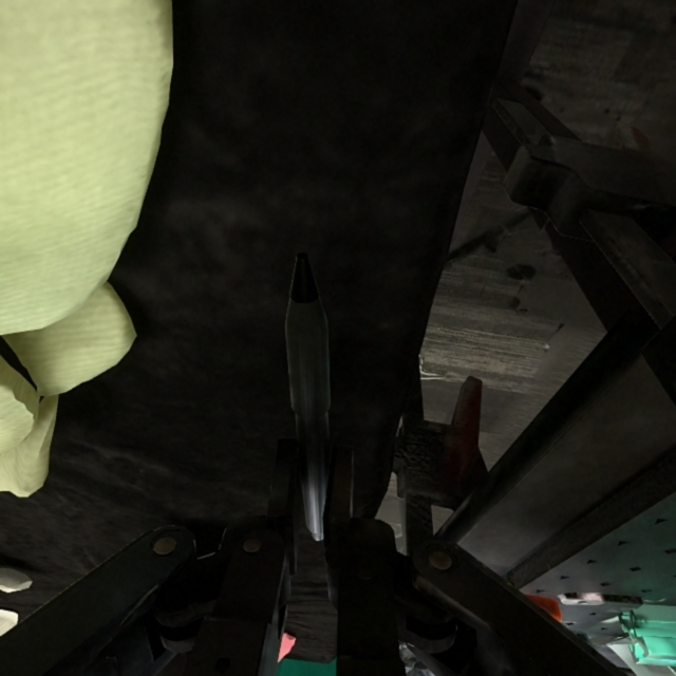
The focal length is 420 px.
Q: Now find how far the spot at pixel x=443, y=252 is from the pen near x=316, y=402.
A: 5.3 cm
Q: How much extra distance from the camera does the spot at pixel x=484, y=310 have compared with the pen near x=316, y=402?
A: 112.4 cm
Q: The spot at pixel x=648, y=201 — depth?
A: 14.8 cm
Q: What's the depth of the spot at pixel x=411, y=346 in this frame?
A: 13.6 cm
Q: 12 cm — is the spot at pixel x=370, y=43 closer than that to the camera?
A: Yes
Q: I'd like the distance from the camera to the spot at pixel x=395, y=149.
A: 9.4 cm
